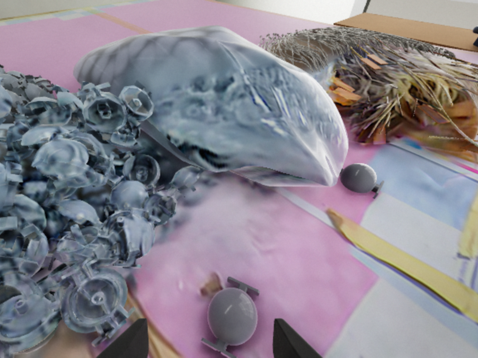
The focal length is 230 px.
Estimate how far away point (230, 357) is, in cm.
10.1
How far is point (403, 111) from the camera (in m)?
0.205
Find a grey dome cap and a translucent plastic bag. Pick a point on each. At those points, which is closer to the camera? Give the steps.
Grey dome cap: pixel (228, 328), depth ≈ 10.2 cm
Translucent plastic bag: pixel (205, 78), depth ≈ 15.4 cm
Comparison: 10.2 < 15.4
Answer: grey dome cap
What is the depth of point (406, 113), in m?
0.205
